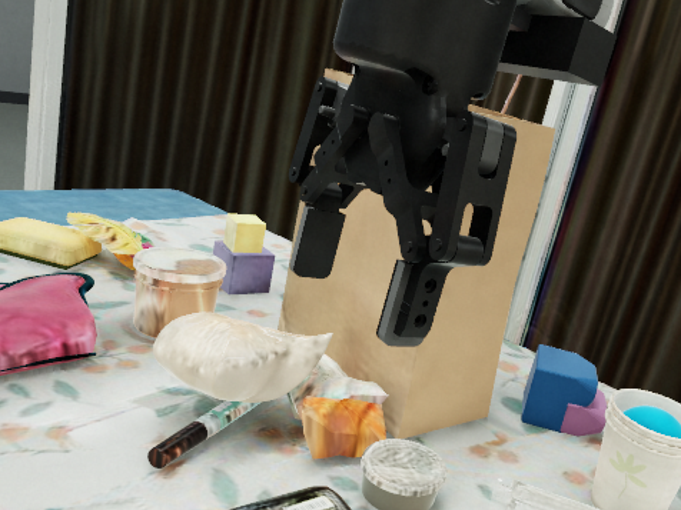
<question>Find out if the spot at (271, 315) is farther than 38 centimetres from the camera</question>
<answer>yes</answer>
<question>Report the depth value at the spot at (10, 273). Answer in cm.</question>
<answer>72 centimetres</answer>
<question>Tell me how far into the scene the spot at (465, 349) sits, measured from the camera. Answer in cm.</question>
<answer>54 centimetres</answer>
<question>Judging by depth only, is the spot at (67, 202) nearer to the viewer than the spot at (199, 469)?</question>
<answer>no</answer>
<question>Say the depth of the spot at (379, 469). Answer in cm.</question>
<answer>44 centimetres</answer>
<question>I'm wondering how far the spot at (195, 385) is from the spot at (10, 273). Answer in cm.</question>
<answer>34 centimetres</answer>
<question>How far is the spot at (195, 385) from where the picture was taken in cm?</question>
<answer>46 centimetres</answer>
